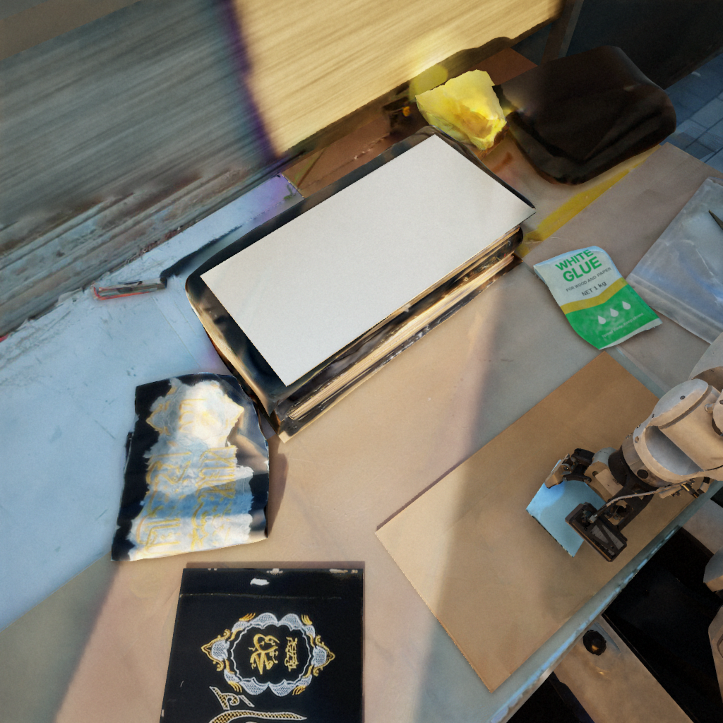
**Question:** Need depth of the flat board at x=321, y=296 from the camera.
[A] 299 centimetres
[B] 44 centimetres
[C] 158 centimetres
[D] 83 centimetres
**Answer:** [D] 83 centimetres

**Question:** Depth reading at the white green glue packet at x=601, y=293?
[A] 67 centimetres
[B] 32 centimetres
[C] 46 centimetres
[D] 97 centimetres
**Answer:** [D] 97 centimetres

**Question:** Please determine whether point x=655, y=498 is closer to the camera than point x=641, y=704.
[A] No
[B] Yes
**Answer:** [B] Yes

**Question:** Is the separation between point x=522, y=94 and the camera under 60 centimetres?
[A] No
[B] Yes
**Answer:** [A] No

**Question:** From this vantage point, how far off is point x=592, y=541?
[A] 14 centimetres
[B] 62 centimetres
[C] 30 centimetres
**Answer:** [B] 62 centimetres

**Question:** What's the depth to point x=296, y=209?
[A] 93 centimetres
[B] 185 centimetres
**Answer:** [A] 93 centimetres

